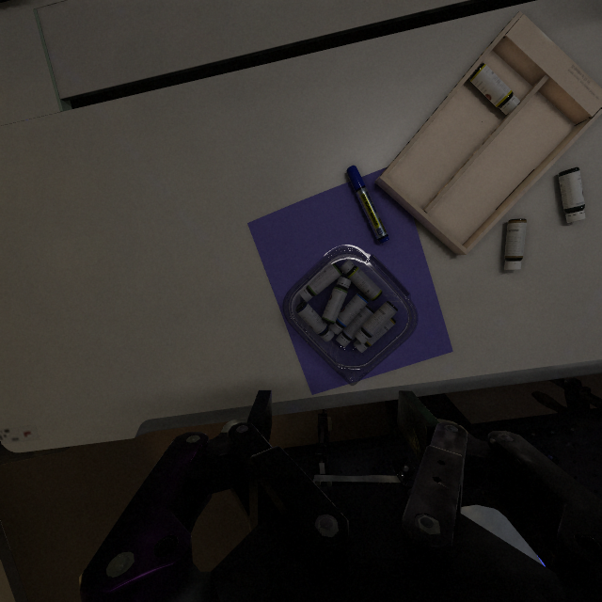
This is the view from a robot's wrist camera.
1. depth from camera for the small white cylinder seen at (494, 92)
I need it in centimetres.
About 42.9cm
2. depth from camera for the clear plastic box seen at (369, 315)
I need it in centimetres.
About 44.4cm
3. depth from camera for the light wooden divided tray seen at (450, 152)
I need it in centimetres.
About 46.4cm
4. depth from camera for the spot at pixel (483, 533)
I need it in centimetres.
About 8.1cm
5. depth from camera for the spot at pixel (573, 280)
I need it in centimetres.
About 48.2cm
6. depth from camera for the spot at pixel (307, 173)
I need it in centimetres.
About 48.4cm
